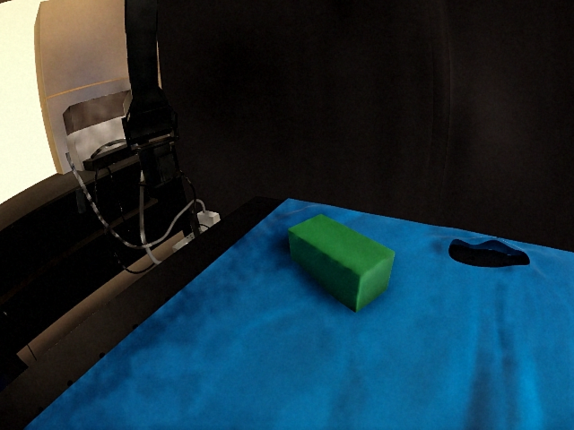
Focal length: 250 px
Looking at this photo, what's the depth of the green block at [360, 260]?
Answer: 0.118 meters.
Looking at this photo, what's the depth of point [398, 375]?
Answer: 0.086 meters.
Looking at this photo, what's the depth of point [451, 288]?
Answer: 0.123 meters.
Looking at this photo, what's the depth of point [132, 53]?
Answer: 0.213 meters.
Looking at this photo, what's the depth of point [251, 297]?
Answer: 0.137 meters.
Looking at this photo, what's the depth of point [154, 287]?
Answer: 0.156 meters.
